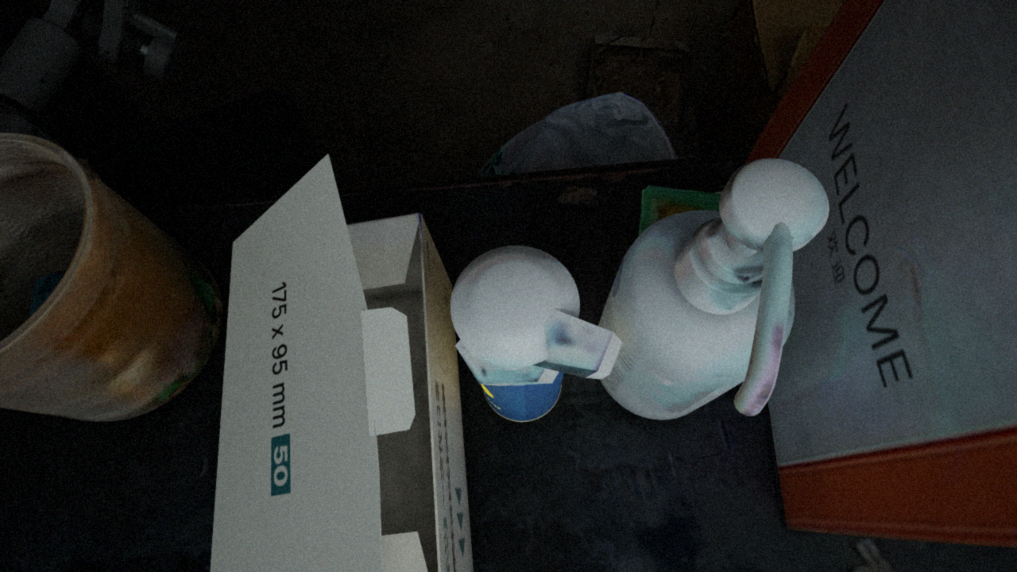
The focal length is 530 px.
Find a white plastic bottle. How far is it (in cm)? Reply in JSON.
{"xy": [725, 324], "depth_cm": 23.0}
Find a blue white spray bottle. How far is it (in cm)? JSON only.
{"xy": [497, 336], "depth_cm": 21.0}
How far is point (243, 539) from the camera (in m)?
0.224
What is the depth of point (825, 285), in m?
0.271
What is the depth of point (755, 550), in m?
0.319
